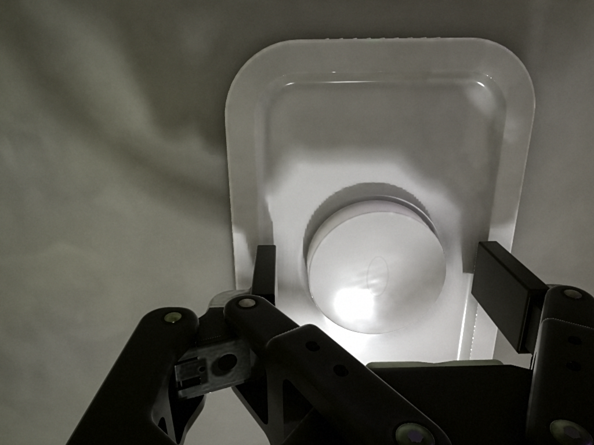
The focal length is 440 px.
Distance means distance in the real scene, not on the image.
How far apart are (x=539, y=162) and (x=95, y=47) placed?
0.616 ft

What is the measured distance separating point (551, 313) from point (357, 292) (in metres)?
0.07

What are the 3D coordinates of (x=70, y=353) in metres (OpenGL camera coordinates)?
(-0.113, -0.065, -0.220)

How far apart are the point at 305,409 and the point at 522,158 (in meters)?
0.12

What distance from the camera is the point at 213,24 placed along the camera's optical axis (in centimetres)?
16.9

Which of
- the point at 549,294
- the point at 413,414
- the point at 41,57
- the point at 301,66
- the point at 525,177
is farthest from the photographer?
the point at 525,177

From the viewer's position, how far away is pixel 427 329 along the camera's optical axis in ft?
0.59

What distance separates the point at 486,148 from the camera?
15.5cm

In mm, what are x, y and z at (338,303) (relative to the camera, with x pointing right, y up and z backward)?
(15, -30, -163)

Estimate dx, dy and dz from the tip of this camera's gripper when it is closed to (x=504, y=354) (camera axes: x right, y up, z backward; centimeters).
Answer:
(7.6, -5.3, -5.4)

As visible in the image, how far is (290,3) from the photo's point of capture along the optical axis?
167 millimetres

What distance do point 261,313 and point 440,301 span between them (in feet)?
0.31

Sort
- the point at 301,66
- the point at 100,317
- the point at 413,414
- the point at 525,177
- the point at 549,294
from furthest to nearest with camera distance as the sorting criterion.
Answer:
the point at 100,317
the point at 525,177
the point at 301,66
the point at 549,294
the point at 413,414

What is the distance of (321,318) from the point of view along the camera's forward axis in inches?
7.01

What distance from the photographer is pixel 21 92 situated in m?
0.18

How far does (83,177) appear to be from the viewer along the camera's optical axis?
0.619ft

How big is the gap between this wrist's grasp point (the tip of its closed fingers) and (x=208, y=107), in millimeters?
89

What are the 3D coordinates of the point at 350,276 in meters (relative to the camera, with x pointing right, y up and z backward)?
(0.019, -0.019, -0.159)

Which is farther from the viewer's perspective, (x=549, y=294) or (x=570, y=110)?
(x=570, y=110)

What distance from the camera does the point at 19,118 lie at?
180 mm

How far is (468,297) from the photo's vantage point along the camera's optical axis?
0.577 ft

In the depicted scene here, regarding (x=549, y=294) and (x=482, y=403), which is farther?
(x=549, y=294)

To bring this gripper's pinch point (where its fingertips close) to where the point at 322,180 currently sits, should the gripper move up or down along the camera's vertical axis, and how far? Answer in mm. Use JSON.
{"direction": "up", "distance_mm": 29}

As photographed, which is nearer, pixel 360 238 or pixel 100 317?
pixel 360 238

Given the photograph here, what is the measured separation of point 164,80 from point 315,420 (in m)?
0.14

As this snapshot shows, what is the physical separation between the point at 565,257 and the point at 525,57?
94mm

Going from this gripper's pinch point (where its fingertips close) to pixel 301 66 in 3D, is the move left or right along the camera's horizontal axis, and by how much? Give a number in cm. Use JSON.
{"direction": "left", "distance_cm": 2.8}
